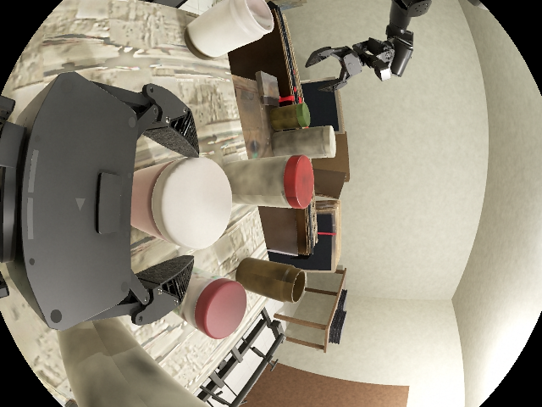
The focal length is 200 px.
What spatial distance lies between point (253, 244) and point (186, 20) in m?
0.55

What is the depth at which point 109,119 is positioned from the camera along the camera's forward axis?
0.05m

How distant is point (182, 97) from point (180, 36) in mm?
136

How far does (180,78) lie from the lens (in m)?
0.29

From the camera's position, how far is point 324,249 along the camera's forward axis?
1.67m

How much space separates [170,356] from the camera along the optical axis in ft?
0.90

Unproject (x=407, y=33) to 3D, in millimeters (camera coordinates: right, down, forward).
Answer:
(545, -676, 457)

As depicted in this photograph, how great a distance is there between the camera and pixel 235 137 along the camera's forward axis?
43.4cm

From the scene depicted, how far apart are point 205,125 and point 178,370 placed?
50.4 cm

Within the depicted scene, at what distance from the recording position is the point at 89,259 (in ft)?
0.15

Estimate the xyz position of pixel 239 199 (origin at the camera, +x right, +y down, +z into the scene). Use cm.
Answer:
(-6.2, -0.7, 38.6)

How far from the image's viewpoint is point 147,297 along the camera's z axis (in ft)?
0.30

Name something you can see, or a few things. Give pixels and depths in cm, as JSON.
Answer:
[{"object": "white open container", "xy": [236, 20], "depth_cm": 22.1}, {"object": "white-lidded jar", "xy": [189, 205], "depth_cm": 17.5}]

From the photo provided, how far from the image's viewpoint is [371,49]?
0.43 metres

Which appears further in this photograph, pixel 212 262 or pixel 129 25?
pixel 212 262

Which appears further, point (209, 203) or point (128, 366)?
point (209, 203)

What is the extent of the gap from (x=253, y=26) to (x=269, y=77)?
1.247ft

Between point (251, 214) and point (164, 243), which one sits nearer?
point (164, 243)
